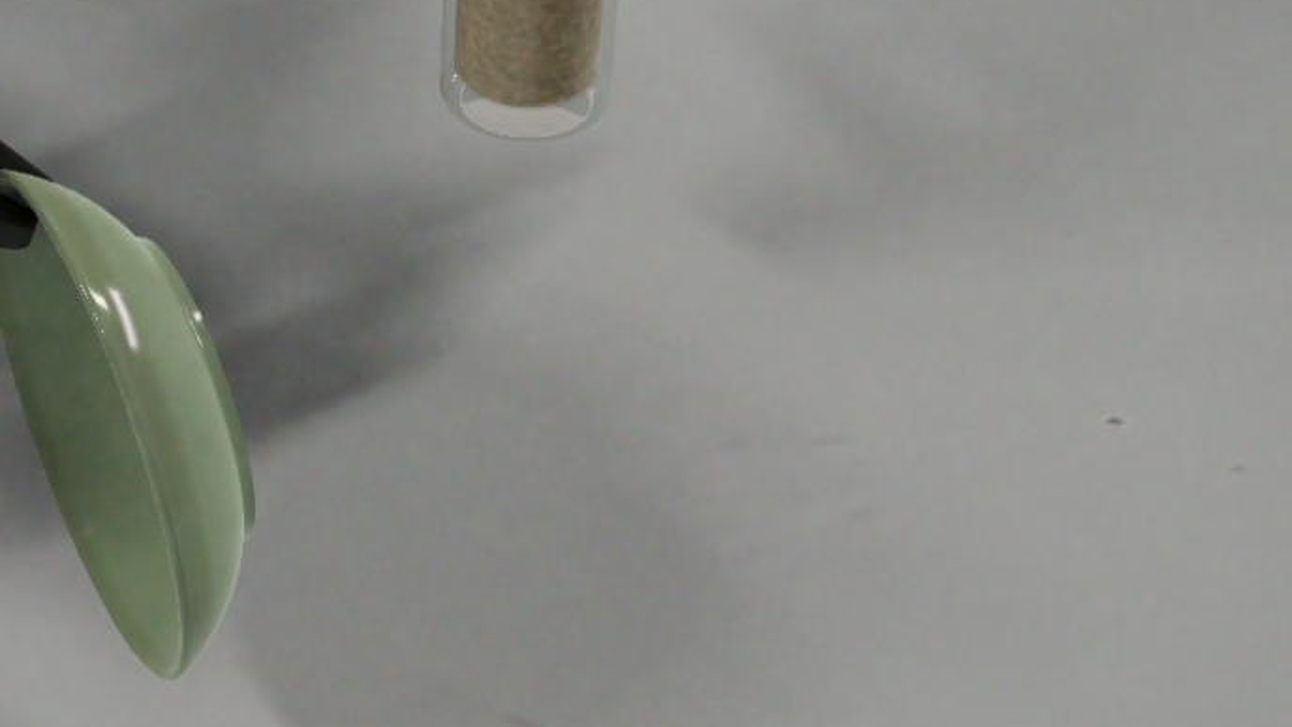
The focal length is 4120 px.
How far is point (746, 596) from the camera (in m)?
0.861
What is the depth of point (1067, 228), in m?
0.976
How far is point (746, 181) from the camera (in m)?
0.988
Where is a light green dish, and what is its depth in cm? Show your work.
Pixel: (87, 395)
Edges: (54, 182), (208, 644)
Span in the image = sqrt((208 - 54)^2 + (644 - 182)^2) = 487 px
Physical span: about 8.8 cm
Distance = focal length * physical span / span in the image = 4120 * 8.8 / 487 = 74.4 cm
